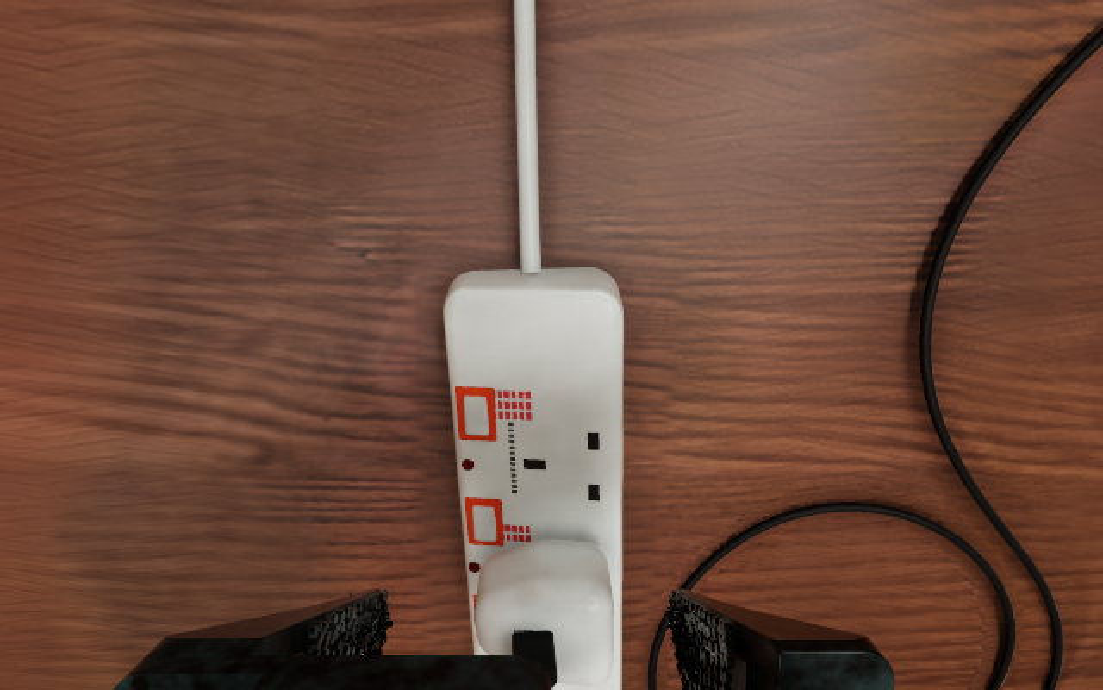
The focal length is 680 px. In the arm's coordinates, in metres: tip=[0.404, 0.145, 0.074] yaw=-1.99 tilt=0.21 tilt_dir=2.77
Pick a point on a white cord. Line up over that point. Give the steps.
White cord: pixel (526, 209)
Where the gripper would land: (533, 480)
Gap right in the image ≈ -0.001 m
Gap up in the image ≈ 0.099 m
Image right, in the arm's axes = (cos(yaw), sin(yaw)) = (cos(-1.99), sin(-1.99)) = (-0.407, -0.913)
Image up, in the arm's axes = (-sin(yaw), cos(yaw)) = (0.913, -0.407)
Move = gap right × image right + gap up × image up = -0.001 × (-0.407, -0.913) + 0.099 × (0.913, -0.407) = (0.091, -0.039) m
New position = tip + move = (0.404, 0.145) + (0.091, -0.039) = (0.495, 0.106) m
Length of the move = √(0.091² + (-0.039)²) = 0.099 m
Lined up already (within 0.02 m)? 0.099 ≥ 0.02, so no
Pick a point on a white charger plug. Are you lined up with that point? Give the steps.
White charger plug: pixel (560, 589)
Where the gripper would land: (533, 480)
Gap right in the image ≈ 0.010 m
Gap up in the image ≈ -0.023 m
Image right, in the arm's axes = (cos(yaw), sin(yaw)) = (cos(-1.99), sin(-1.99)) = (-0.407, -0.913)
Image up, in the arm's axes = (-sin(yaw), cos(yaw)) = (0.913, -0.407)
Move = gap right × image right + gap up × image up = 0.010 × (-0.407, -0.913) + (-0.023) × (0.913, -0.407) = (-0.025, 0.000) m
New position = tip + move = (0.404, 0.145) + (-0.025, 0.000) = (0.379, 0.145) m
Length of the move = √((-0.025)² + 0.000²) = 0.025 m
Lined up (within 0.02 m)? 0.025 ≥ 0.02, so no
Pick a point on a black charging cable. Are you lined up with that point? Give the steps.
Black charging cable: pixel (1043, 95)
Where the gripper would land: (533, 480)
Gap right in the image ≈ 0.175 m
Gap up in the image ≈ 0.137 m
Image right, in the arm's axes = (cos(yaw), sin(yaw)) = (cos(-1.99), sin(-1.99)) = (-0.407, -0.913)
Image up, in the arm's axes = (-sin(yaw), cos(yaw)) = (0.913, -0.407)
Move = gap right × image right + gap up × image up = 0.175 × (-0.407, -0.913) + 0.137 × (0.913, -0.407) = (0.054, -0.216) m
New position = tip + move = (0.404, 0.145) + (0.054, -0.216) = (0.458, -0.071) m
Length of the move = √(0.054² + (-0.216)²) = 0.223 m
Lined up (within 0.02 m)? 0.223 ≥ 0.02, so no
